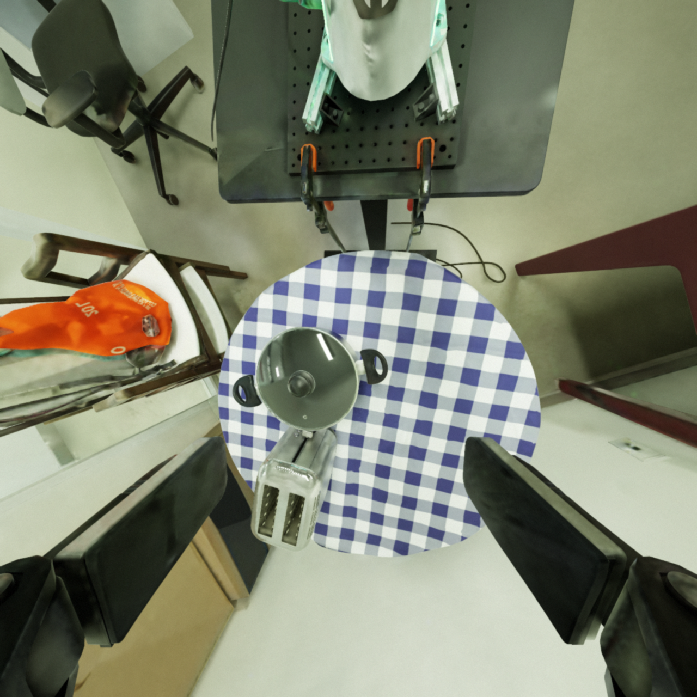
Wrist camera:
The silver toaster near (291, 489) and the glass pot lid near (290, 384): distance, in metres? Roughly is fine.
0.22 m

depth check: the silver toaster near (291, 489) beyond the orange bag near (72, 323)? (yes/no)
No

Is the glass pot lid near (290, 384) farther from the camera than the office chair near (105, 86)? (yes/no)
No

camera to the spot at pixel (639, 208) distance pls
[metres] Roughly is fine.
1.00 m

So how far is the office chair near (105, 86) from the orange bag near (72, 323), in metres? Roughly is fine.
1.03 m

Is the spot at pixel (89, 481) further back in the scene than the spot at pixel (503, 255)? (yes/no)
No

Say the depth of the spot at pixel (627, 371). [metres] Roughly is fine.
1.08 m

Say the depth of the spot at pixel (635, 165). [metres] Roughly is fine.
0.98 m

